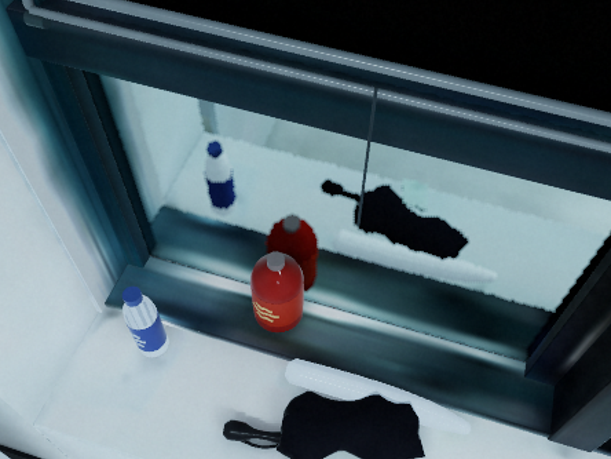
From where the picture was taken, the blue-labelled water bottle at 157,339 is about 1177mm away.
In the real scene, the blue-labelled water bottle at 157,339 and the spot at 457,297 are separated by 564mm, point to point.
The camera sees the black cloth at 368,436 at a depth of 1078mm.
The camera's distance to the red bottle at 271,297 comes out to 1125mm.
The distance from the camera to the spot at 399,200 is 939mm.
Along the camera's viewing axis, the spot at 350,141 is 871mm out.
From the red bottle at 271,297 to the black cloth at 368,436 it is 299mm.
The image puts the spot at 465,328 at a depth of 1177mm.
